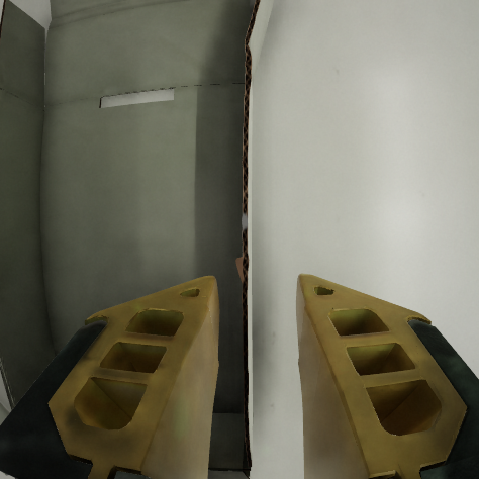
The arm's lateral step to align the jaws with pixel [58, 86] is 91 mm to the left.
In this image, the depth of pixel [58, 86] is roughly 119 mm.
